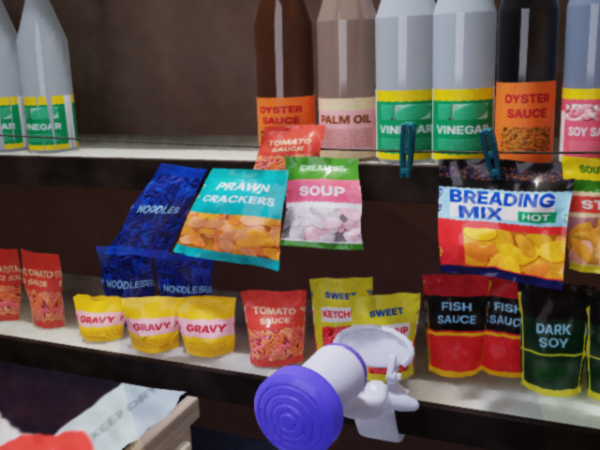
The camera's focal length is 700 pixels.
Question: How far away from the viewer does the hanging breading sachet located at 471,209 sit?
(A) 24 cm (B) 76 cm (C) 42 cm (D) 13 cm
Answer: B

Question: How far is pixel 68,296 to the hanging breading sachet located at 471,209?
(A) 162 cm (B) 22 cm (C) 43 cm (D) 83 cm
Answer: D

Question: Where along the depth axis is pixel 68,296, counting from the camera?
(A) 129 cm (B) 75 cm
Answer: A

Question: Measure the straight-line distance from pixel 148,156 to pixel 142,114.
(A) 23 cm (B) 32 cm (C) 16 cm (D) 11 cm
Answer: B

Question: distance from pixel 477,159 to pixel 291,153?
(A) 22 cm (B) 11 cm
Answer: A

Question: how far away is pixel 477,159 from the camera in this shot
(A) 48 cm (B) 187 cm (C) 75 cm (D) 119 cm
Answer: C

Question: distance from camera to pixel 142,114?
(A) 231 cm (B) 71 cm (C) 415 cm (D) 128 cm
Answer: D

